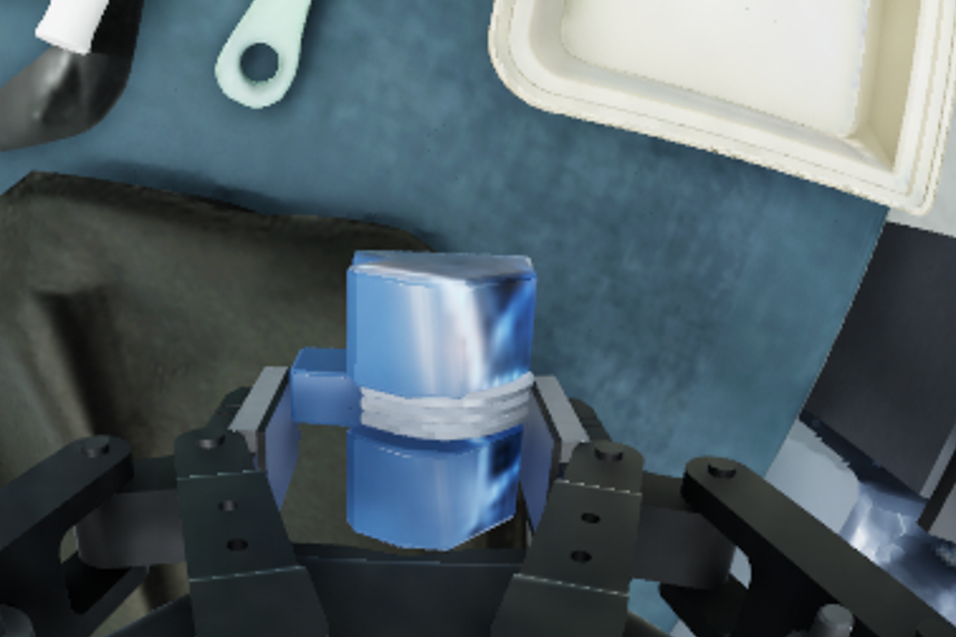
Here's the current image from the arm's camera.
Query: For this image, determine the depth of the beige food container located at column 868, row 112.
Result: 25.0 centimeters.
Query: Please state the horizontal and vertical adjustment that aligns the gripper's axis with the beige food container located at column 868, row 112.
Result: Right by 19.4 centimeters and up by 8.1 centimeters.
